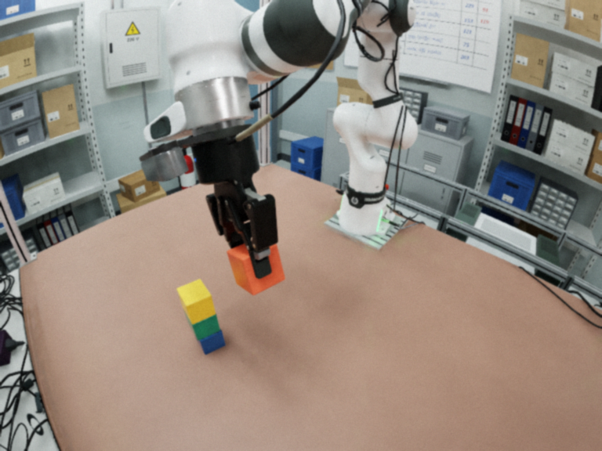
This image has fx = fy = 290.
true distance the green block at [210, 326] to the yellow block at [196, 304] (cm):
7.2
sensor-to-green block at [210, 326] distance (cm):
50.5
3D distance between the orange block at [244, 272] and the spot at [357, 223] (cm):
60.2
the orange block at [244, 272] depth (from camera) (cm):
34.8
depth reading for the spot at [223, 167] (cm):
29.9
point-to-point distance the spot at [223, 167]–the spot at [130, 214] (cm):
87.0
which nearer the spot at [357, 223] or the yellow block at [196, 304]:
yellow block at [196, 304]
deeper of the spot at [130, 214] and the spot at [306, 28]:
spot at [130, 214]
